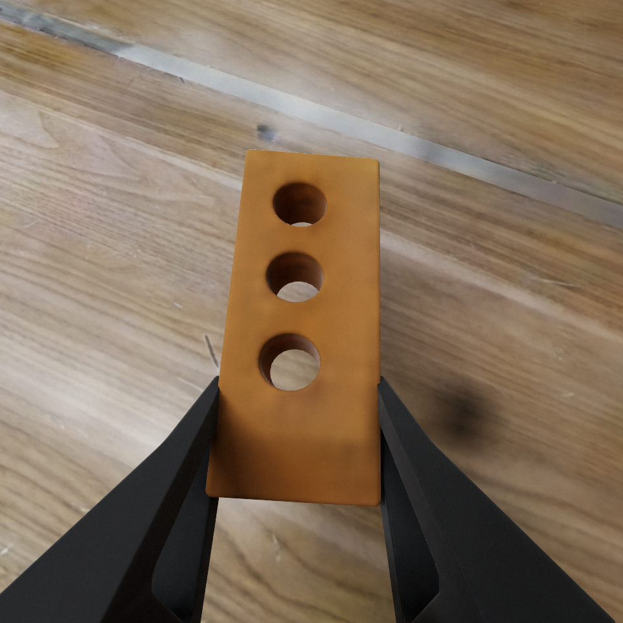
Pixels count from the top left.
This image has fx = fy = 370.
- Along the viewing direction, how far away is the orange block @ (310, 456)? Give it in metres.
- 0.107 m.
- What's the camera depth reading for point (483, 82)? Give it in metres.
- 0.291 m.
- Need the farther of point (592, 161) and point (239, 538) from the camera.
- Point (592, 161).
